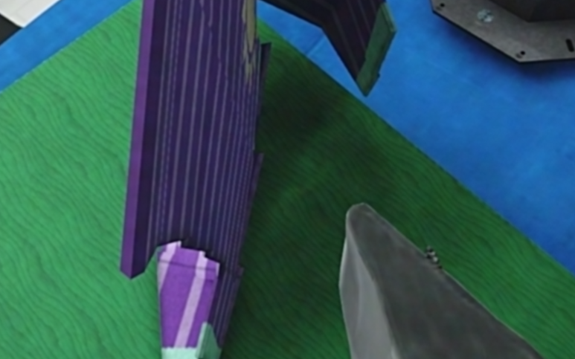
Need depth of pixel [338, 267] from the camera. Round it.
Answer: 19 inches
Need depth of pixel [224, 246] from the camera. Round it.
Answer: 15 inches
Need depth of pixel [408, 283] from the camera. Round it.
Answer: 3 inches
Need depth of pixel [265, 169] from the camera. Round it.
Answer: 21 inches
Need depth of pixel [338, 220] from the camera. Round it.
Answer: 20 inches
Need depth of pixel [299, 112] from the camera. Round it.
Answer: 22 inches
